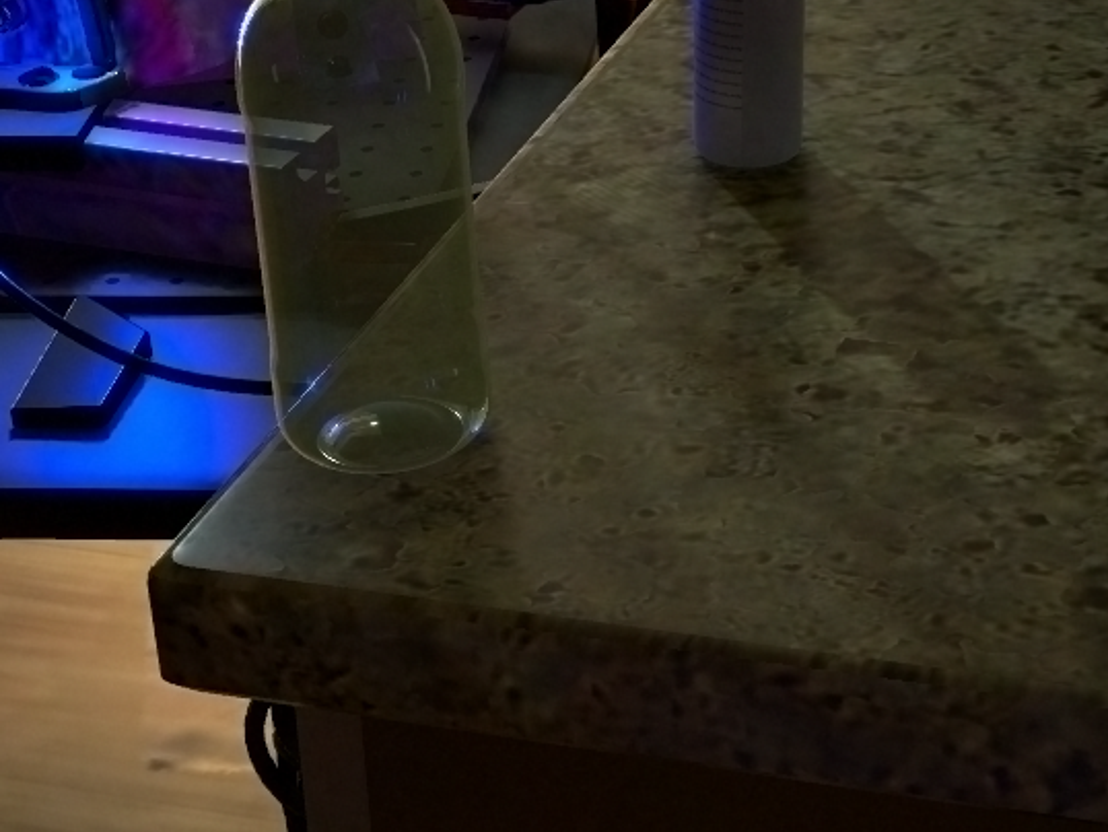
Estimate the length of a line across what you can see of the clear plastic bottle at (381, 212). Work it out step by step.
Physical size ≈ 5.7 cm
Edge pixels: (255, 225), (473, 204)
Apparent size = √((473 − 255)² + (225 − 204)²) = 219 px
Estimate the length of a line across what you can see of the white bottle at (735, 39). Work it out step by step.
Physical size ≈ 3.6 cm
Edge pixels: (694, 39), (805, 39)
Apparent size = 805 − 694 = 111 px
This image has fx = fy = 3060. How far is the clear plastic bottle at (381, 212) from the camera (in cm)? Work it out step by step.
Depth = focal length × physical size ÷ apparent size = 3060 × 5.7 ÷ 219 = 79.6 cm
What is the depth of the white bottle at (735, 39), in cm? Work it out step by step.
Depth = focal length × physical size ÷ apparent size = 3060 × 3.6 ÷ 111 = 99.2 cm
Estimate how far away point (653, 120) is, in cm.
103.6
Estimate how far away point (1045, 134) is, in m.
1.009
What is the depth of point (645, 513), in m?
0.802
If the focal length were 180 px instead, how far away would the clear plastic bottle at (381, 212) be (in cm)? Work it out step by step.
Depth = focal length × physical size ÷ apparent size = 180 × 5.7 ÷ 219 = 4.7 cm
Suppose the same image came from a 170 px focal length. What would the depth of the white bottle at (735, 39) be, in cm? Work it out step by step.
Depth = focal length × physical size ÷ apparent size = 170 × 3.6 ÷ 111 = 5.5 cm
